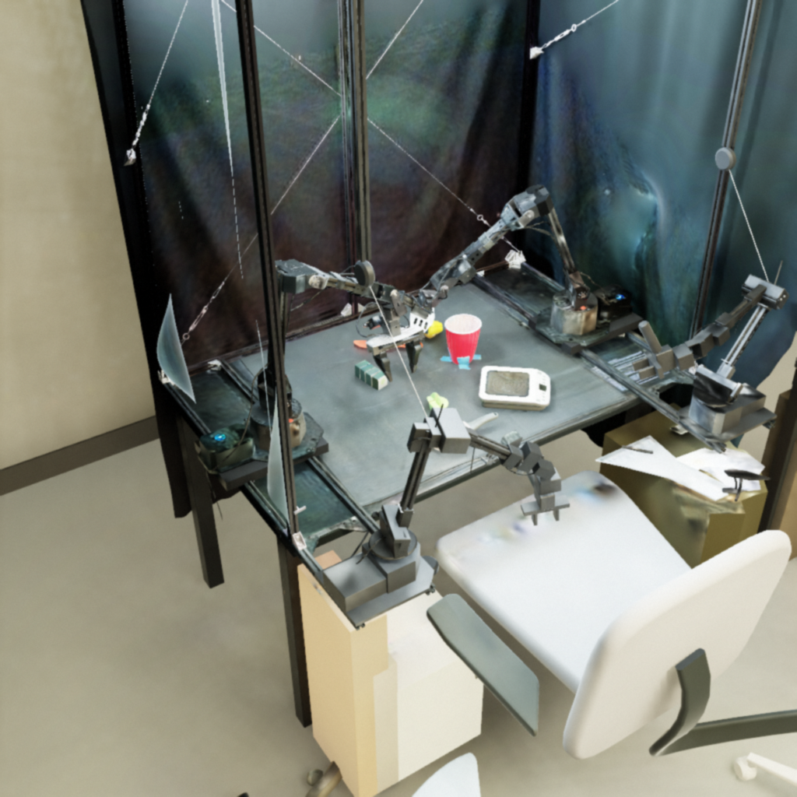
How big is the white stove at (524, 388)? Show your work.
Actual size ≈ 18.4 cm
Endpoints: (479, 386), (550, 390)
Apparent size = √((550 − 479)² + (390 − 386)²) = 71 px
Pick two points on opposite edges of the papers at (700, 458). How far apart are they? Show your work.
Actual size ≈ 13.4 cm
Endpoints: (678, 460), (728, 457)
Apparent size = √((728 − 678)² + (460 − 457)²) = 50 px
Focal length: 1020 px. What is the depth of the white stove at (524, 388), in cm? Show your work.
Depth = focal length × actual size ÷ apparent size = 1020 × 18.4 ÷ 71 = 264.3 cm
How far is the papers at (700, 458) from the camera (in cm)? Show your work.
Depth = focal length × actual size ÷ apparent size = 1020 × 13.4 ÷ 50 = 273.4 cm
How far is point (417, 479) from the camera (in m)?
2.003
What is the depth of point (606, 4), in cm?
260.7
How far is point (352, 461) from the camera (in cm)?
247.5
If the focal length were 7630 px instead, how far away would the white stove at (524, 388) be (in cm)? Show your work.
Depth = focal length × actual size ÷ apparent size = 7630 × 18.4 ÷ 71 = 1977.4 cm
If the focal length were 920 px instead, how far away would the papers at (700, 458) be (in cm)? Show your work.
Depth = focal length × actual size ÷ apparent size = 920 × 13.4 ÷ 50 = 246.6 cm
